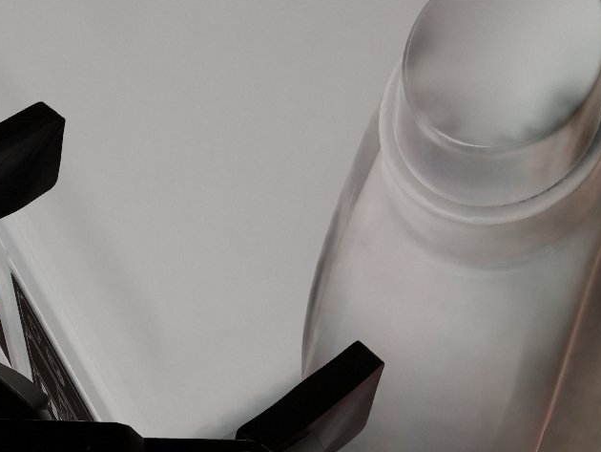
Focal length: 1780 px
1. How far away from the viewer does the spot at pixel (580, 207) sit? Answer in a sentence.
The distance from the camera to the spot at pixel (580, 207) is 42.9 centimetres.
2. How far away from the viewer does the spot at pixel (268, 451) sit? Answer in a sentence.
The distance from the camera to the spot at pixel (268, 451) is 32.2 centimetres.
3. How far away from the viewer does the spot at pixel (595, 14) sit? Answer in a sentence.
The distance from the camera to the spot at pixel (595, 14) is 39.4 centimetres.
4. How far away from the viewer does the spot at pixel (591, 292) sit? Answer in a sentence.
The distance from the camera to the spot at pixel (591, 292) is 45.7 centimetres.
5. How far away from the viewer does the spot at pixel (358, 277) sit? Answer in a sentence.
The distance from the camera to the spot at pixel (358, 277) is 44.4 centimetres.
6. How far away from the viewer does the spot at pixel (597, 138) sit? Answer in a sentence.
The distance from the camera to the spot at pixel (597, 138) is 41.3 centimetres.
